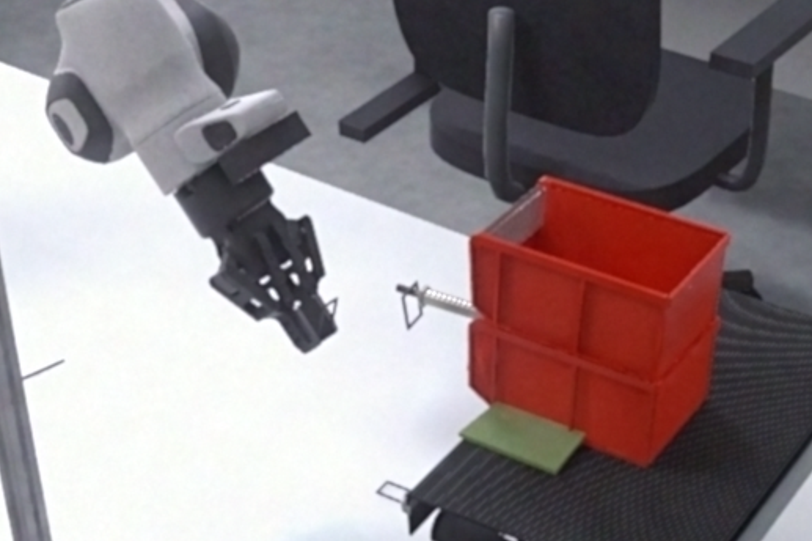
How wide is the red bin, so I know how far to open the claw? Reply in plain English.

About 0.4 ft across.

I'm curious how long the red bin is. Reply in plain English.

Probably 0.6 ft.

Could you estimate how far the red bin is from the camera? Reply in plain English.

I'd say 4.7 ft.

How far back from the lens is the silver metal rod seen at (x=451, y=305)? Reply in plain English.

It's 4.8 ft away.

